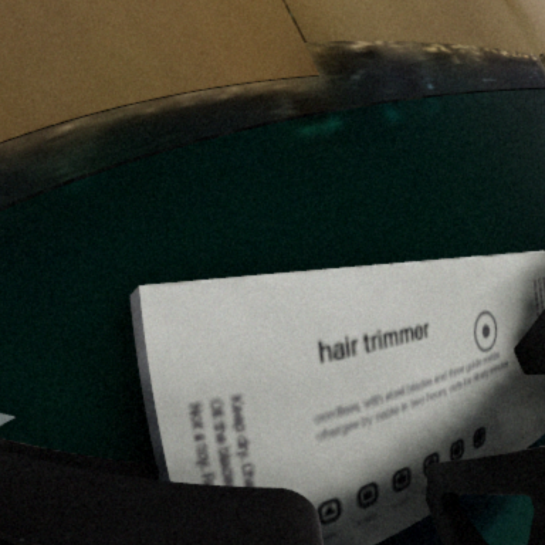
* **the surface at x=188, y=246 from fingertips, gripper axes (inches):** 1.5 to the left, 3.3 up, 0.5 forward
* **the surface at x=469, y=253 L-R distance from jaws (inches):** 3.9 to the right
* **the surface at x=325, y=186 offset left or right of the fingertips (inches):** 0.6 to the right
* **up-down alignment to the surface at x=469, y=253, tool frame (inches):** 3.7 up
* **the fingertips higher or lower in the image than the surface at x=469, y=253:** lower
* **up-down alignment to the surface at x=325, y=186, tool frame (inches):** 4.5 up
